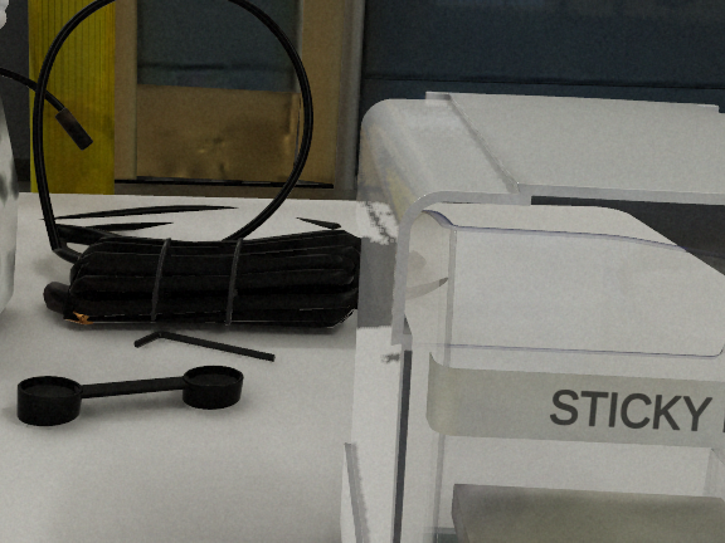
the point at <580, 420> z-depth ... 0.205 metres.
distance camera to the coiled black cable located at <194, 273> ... 0.509 metres.
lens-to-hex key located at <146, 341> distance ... 0.491 metres.
